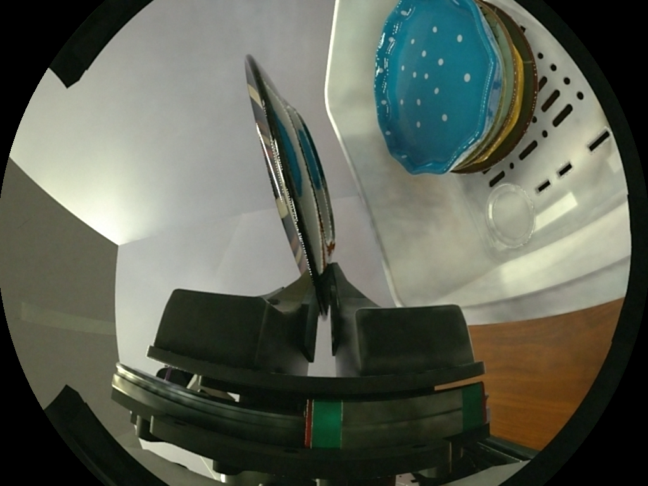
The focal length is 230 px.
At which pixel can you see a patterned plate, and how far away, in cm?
(286, 128), 8.3 cm

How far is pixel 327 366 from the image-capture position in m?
0.566

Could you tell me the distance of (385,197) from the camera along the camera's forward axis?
254 millimetres

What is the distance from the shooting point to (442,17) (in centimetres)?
10.3

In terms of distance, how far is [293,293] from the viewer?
0.296ft

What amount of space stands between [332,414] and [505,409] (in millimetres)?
420

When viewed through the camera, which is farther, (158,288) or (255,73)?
(158,288)

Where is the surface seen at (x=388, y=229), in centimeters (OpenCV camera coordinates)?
(7.1, -1.5, 24.1)

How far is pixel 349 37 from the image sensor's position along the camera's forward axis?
8.12 inches

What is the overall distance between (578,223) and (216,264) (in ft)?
2.583

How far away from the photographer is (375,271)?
26.96 inches

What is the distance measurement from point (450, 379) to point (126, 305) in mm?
914

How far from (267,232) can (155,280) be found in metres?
0.431

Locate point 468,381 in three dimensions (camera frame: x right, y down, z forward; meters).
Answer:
(0.274, 0.263, 0.308)

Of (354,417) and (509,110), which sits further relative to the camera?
(509,110)

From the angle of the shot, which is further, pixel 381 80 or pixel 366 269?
pixel 366 269

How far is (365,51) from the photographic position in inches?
8.99

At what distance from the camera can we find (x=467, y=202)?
25.1cm

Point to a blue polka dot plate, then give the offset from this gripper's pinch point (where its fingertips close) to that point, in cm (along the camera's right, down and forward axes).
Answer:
(438, 92), offset (10.1, -14.4, 0.6)
